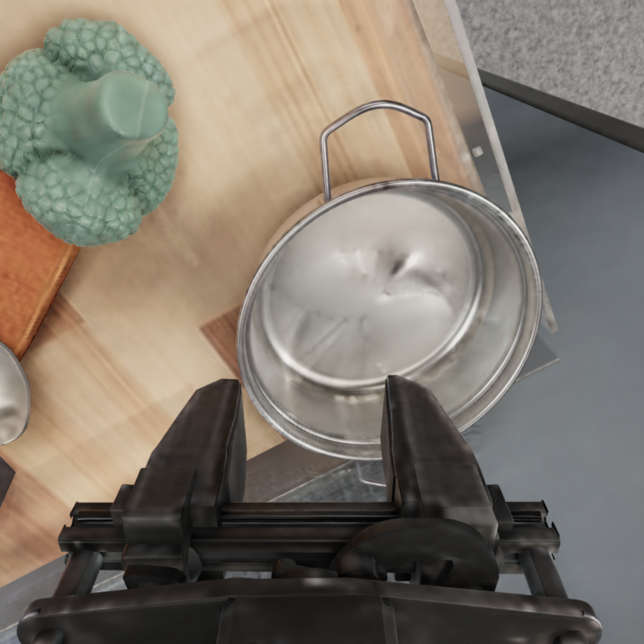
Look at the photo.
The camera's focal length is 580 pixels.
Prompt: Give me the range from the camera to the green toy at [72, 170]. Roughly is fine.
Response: approximately 14 cm

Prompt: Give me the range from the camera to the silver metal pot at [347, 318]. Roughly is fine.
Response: approximately 22 cm

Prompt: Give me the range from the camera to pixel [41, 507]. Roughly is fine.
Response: approximately 24 cm

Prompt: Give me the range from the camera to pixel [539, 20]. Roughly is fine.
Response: approximately 75 cm

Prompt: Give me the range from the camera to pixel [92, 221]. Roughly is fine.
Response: approximately 14 cm

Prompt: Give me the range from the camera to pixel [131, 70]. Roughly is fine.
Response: approximately 15 cm

